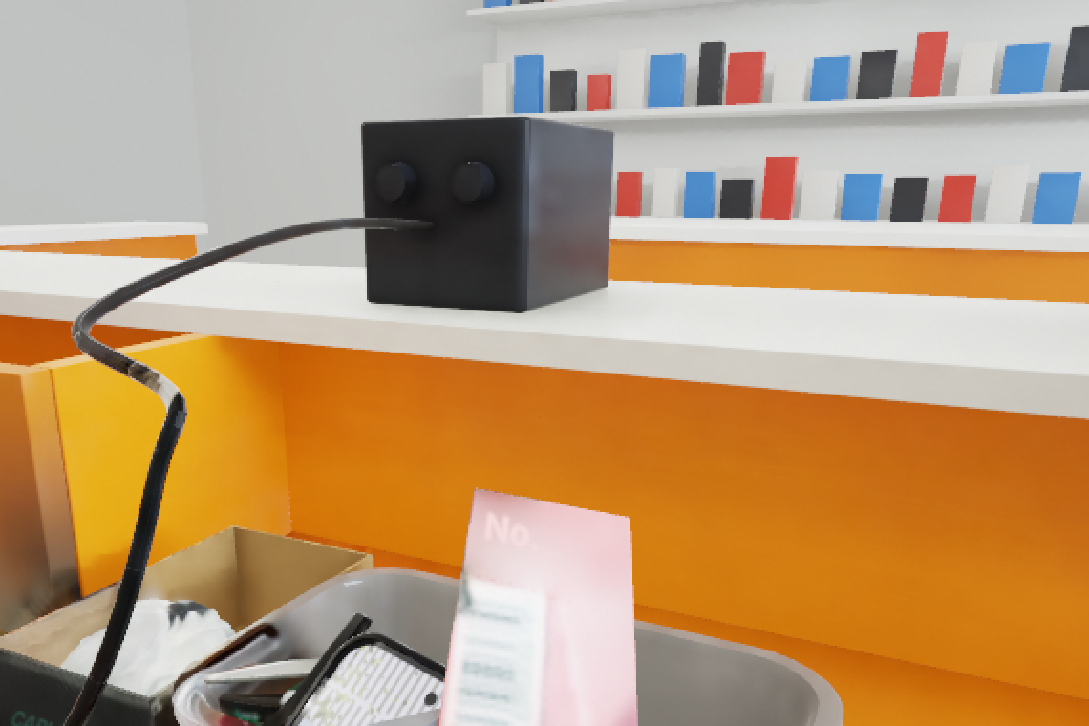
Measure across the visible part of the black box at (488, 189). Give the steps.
True span ≈ 10.6 cm
Endpoints: (488, 116), (488, 310)
Span in the image = 310 - 116 = 194 px
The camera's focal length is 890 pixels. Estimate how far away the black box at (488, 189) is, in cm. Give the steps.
Depth = focal length · true span / span in the image = 890 · 10.6 / 194 = 48.6 cm
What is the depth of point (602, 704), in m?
0.12
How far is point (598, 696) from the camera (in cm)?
12.0
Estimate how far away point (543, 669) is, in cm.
12.2
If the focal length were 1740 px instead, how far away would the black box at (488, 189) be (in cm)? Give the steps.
Depth = focal length · true span / span in the image = 1740 · 10.6 / 194 = 95.1 cm
